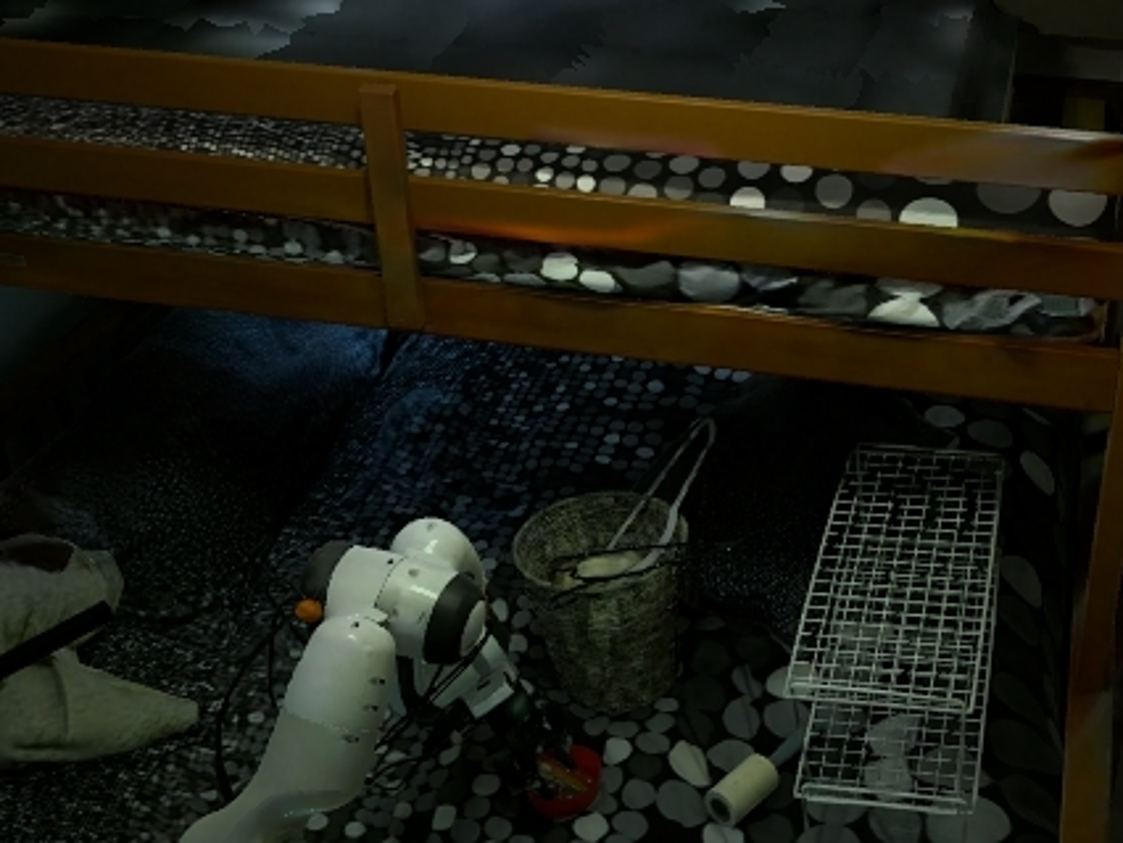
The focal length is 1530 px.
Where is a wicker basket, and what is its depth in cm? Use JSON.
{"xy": [578, 620], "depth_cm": 234.8}
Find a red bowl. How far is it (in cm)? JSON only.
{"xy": [583, 762], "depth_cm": 233.7}
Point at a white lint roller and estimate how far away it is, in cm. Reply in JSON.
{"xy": [726, 791], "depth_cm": 224.7}
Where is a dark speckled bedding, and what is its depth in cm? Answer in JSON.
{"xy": [185, 435], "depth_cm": 293.1}
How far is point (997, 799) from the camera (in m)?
2.248
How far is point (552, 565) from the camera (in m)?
2.495
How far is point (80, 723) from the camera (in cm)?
232.5
